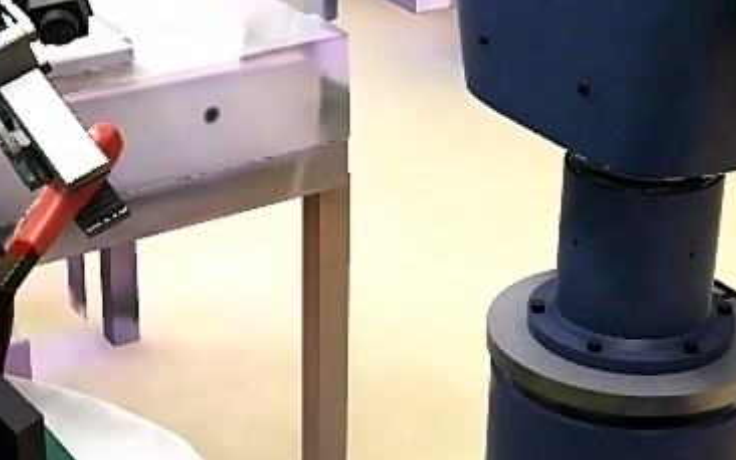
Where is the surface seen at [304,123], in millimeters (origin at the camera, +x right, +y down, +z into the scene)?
(-67, -112, 1946)

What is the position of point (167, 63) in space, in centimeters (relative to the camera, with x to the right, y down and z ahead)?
(-20.1, -16.7, 186.0)

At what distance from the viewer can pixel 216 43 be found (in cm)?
191.0

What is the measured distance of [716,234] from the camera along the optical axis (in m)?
1.150

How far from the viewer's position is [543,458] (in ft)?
3.823

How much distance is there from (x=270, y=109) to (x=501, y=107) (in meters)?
0.826

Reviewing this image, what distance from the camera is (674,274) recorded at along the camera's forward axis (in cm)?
113.4

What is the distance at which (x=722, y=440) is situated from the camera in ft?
3.788

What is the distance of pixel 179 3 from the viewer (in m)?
2.025

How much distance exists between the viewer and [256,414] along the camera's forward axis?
2.661 m

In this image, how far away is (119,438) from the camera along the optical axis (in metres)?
2.040

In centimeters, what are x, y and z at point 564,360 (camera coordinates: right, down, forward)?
(12.3, 8.2, 115.6)

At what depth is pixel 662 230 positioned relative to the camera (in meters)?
1.118
